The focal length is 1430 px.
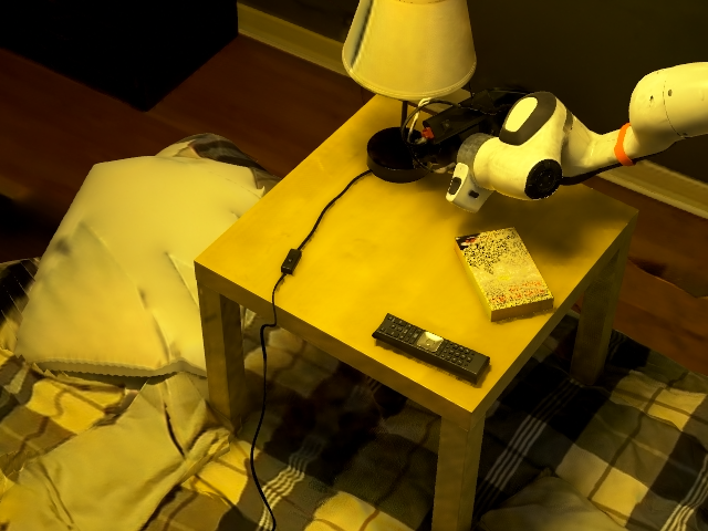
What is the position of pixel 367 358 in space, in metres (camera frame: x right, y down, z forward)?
(0.022, 0.148, 2.251)

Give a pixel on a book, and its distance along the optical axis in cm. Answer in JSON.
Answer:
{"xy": [502, 258], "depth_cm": 235.5}

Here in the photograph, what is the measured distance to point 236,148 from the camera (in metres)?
3.21

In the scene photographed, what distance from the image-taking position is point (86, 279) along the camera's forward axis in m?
2.77

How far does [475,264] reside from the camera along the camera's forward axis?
2344mm

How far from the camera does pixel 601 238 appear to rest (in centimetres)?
243.1

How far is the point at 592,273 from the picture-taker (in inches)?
94.69

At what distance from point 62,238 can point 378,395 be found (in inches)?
28.62

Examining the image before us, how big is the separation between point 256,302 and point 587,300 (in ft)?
2.14

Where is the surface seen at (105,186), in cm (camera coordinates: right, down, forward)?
(-51.5, -16.4, 295.4)

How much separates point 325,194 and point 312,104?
188.8 cm

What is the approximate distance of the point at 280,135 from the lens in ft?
13.93

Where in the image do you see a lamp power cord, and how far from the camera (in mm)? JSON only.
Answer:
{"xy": [289, 266], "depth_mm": 2357}

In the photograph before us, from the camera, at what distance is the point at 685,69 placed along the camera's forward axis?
6.916 feet

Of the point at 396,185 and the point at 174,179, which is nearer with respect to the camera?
the point at 396,185

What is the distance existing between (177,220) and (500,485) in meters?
0.84

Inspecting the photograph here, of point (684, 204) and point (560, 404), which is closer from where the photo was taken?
point (560, 404)

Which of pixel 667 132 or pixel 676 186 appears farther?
pixel 676 186

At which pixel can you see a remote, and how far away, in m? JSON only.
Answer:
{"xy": [425, 340], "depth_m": 2.235}

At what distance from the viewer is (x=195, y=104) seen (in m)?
4.34
